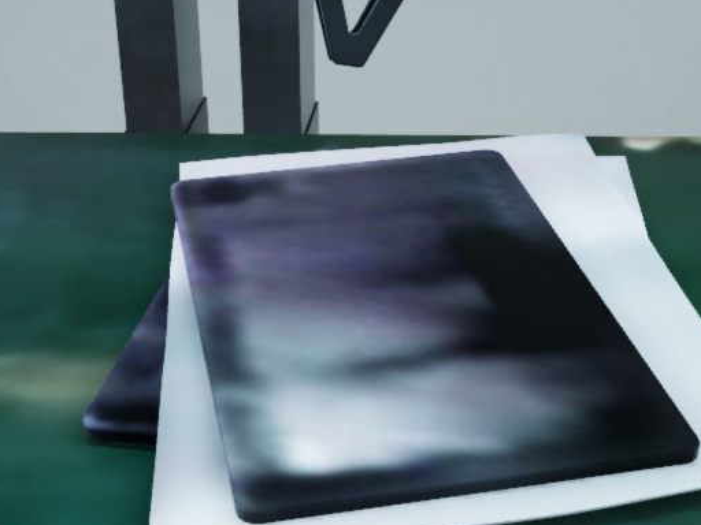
Depth ordering question: pixel <598, 186> in front of pixel <222, 334> relative to the camera?
no
Seen from the camera, which is farther off, pixel <186, 52> or pixel <447, 297>?
Farther: pixel <186, 52>
Estimate depth: pixel <366, 54>. Measure in cm.
Somewhere near 59.5 centimetres.
Give the 3D distance separating the black panel @ <332, 271> and pixel <366, 54>. Measure in cm.
It's about 12.6 centimetres.
What's the 3D distance pixel <447, 297> to pixel <222, 334>? Measure in cm.
That's roughly 8.9 centimetres.
